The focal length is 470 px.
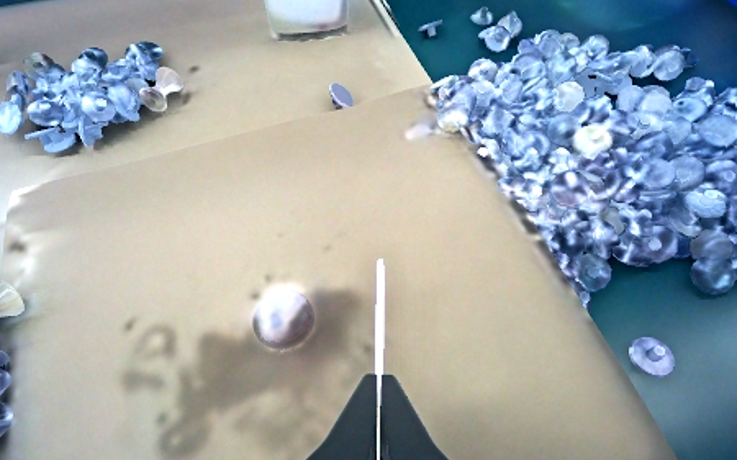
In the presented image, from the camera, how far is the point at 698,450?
142mm

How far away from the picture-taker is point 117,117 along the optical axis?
0.22m

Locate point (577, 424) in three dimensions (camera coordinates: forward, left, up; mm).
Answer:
(133, -60, -56)

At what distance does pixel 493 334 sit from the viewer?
14.9 centimetres

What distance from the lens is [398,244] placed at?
0.17m

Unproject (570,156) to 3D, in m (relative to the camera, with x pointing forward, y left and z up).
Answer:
(0.183, -0.079, 0.029)

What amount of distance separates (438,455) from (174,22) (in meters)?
0.29

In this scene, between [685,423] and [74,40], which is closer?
[685,423]

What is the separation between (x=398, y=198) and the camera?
0.18 metres

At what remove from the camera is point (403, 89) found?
238mm

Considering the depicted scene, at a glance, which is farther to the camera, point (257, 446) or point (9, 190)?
point (9, 190)

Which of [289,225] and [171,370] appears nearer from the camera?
[171,370]

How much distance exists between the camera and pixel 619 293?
0.573 feet

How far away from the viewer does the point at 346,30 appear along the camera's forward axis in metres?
0.27

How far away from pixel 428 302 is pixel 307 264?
0.04 meters

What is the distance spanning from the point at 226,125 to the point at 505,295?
151 mm

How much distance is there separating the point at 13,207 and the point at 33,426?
3.89 inches

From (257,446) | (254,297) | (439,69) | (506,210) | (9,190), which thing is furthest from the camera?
(439,69)

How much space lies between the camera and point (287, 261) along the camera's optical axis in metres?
0.17

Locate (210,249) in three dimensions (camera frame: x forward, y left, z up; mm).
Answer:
(172, 58, -7)

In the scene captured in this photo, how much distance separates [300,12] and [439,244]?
160 mm

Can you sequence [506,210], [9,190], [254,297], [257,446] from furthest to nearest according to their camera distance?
1. [9,190]
2. [506,210]
3. [254,297]
4. [257,446]

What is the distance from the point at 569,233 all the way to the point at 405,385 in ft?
0.29
